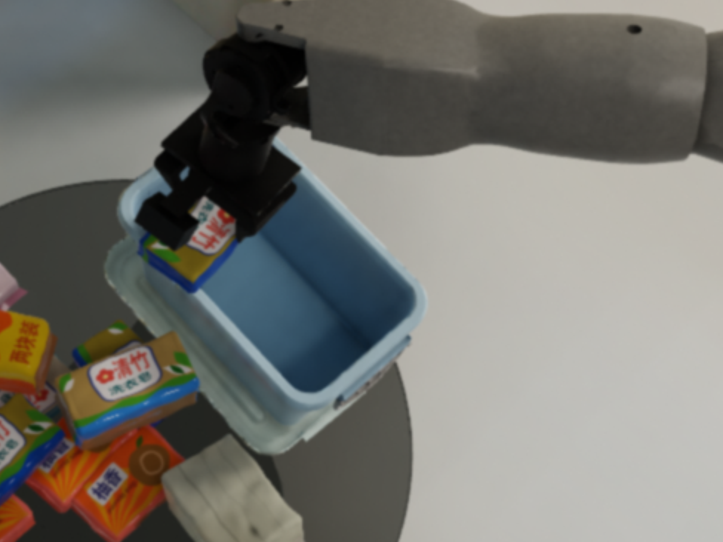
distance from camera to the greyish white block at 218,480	1076 millimeters
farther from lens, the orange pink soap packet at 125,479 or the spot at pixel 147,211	the orange pink soap packet at 125,479
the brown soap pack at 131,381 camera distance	1067 millimeters
